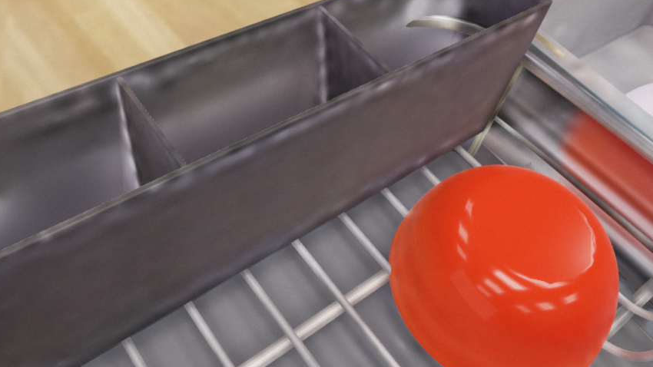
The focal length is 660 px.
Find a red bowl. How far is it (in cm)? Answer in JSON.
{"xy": [494, 320], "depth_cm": 27.5}
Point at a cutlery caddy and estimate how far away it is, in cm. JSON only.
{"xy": [115, 229], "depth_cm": 21.3}
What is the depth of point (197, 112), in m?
0.288
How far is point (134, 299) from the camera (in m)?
0.252
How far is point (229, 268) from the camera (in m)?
0.288
